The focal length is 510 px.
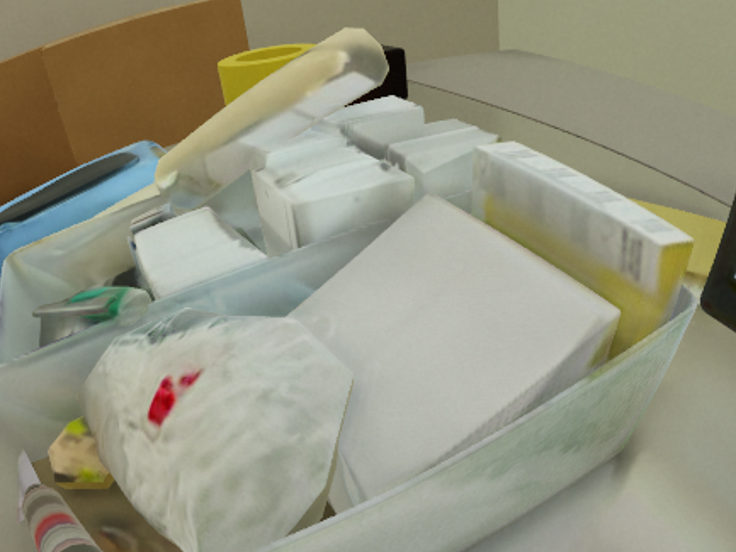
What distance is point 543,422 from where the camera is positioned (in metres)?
0.137

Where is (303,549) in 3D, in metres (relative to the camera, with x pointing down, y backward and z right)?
(0.066, -0.112, -0.015)

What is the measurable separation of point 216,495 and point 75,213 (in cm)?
30.3

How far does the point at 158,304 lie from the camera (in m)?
0.195

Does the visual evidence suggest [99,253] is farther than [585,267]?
Yes

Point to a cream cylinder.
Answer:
[215,141]

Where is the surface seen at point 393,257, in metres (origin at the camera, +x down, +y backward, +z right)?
(-0.007, -0.202, 0.010)

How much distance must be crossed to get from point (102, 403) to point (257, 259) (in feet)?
0.284

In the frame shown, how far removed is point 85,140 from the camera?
1201 millimetres

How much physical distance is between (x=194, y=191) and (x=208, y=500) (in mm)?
190

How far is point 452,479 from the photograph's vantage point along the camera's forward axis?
0.418 feet

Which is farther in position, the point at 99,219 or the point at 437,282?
the point at 99,219

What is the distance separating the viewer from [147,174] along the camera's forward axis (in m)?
0.361

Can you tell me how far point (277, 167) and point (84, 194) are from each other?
0.626 feet

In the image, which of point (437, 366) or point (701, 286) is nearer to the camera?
point (437, 366)

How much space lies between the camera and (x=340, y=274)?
0.657 ft

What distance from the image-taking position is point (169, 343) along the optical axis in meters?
0.159

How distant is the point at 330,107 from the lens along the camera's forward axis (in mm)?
255
